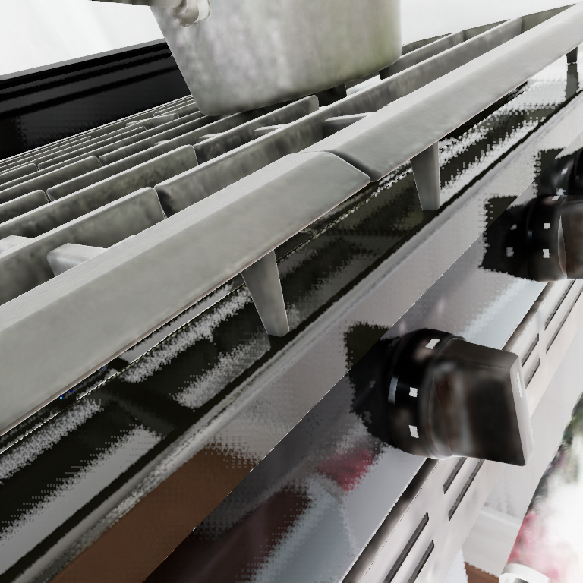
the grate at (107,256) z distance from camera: 12.7cm
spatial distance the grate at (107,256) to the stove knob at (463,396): 13.7cm
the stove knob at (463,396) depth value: 19.2cm
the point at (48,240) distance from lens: 16.3cm
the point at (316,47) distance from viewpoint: 30.6cm
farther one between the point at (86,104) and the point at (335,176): The point at (86,104)
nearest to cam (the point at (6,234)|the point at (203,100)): The point at (6,234)
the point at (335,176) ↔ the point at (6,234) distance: 13.3cm
